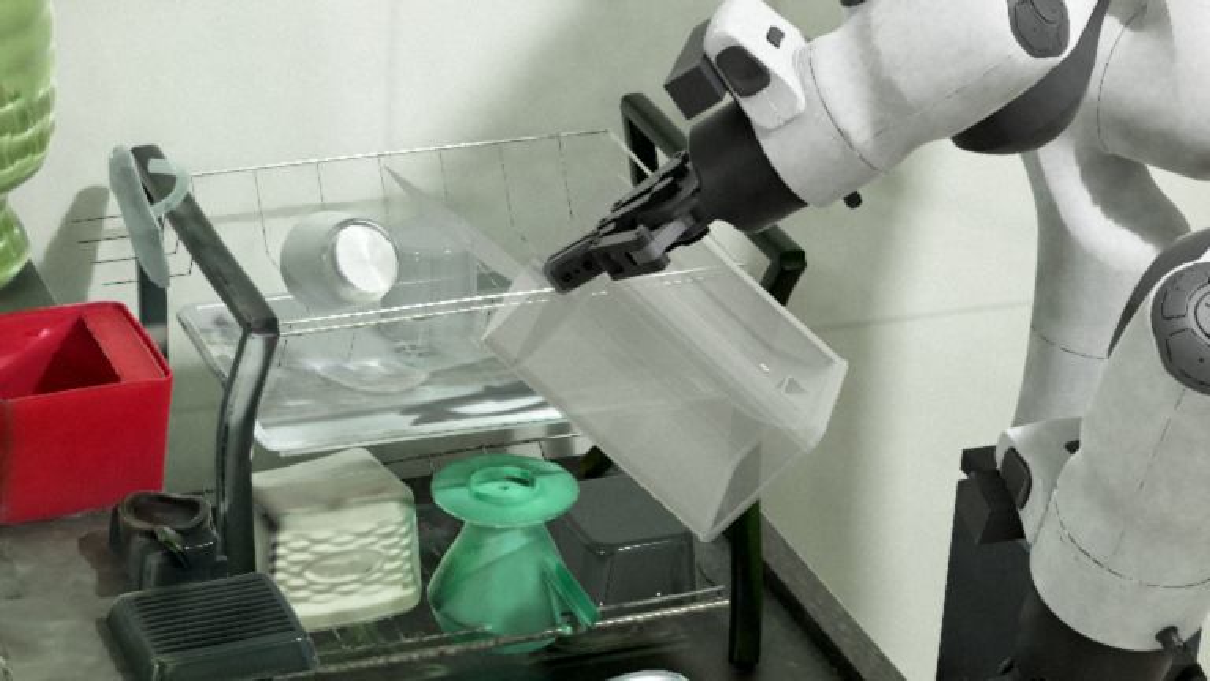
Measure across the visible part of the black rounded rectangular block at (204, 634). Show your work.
Real size ≈ 10.4 cm
Edge pixels: (120, 648), (299, 619)
Size in pixels = √((299 − 120)² + (648 − 619)²) = 181 px
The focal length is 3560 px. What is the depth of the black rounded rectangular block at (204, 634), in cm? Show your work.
Distance from the camera = focal length × real size ÷ size in pixels = 3560 × 10.4 ÷ 181 = 204.6 cm
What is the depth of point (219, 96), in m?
2.69
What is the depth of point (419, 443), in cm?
289.1
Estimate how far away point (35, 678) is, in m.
2.03
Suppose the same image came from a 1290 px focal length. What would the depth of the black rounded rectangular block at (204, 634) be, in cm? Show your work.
Distance from the camera = focal length × real size ÷ size in pixels = 1290 × 10.4 ÷ 181 = 74.1 cm
